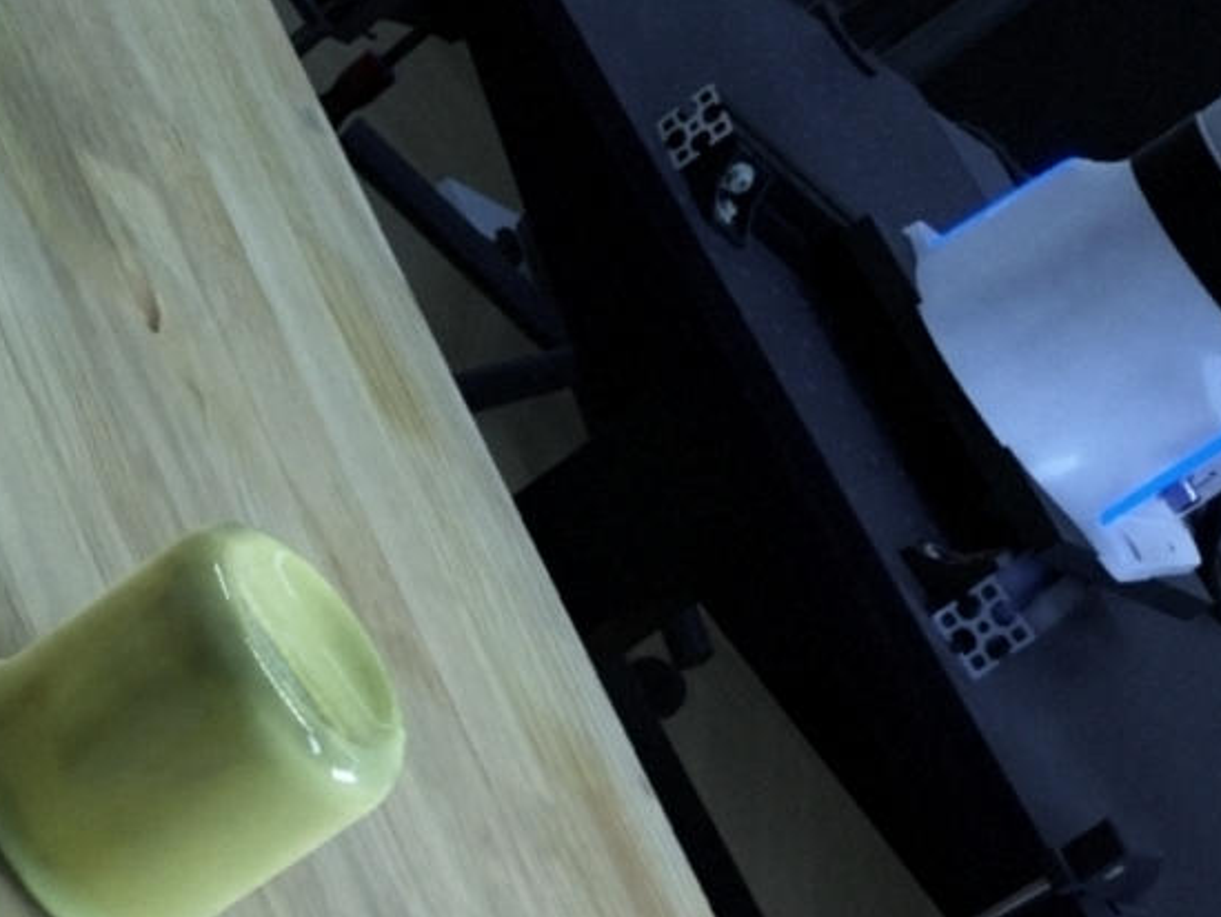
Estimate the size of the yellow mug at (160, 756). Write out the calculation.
Actual size ≈ 11.8 cm
Edge pixels: (0, 863), (359, 624)
Size in pixels = √((359 - 0)² + (863 - 624)²) = 431 px
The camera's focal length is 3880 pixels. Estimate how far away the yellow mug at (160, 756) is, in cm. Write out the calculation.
Depth = focal length · actual size / size in pixels = 3880 · 11.8 / 431 = 106.2 cm
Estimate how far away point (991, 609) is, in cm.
152.4
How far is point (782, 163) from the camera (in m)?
1.663
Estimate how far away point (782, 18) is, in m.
2.017
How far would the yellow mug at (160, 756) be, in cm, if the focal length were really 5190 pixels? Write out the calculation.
Depth = focal length · actual size / size in pixels = 5190 · 11.8 / 431 = 142.1 cm
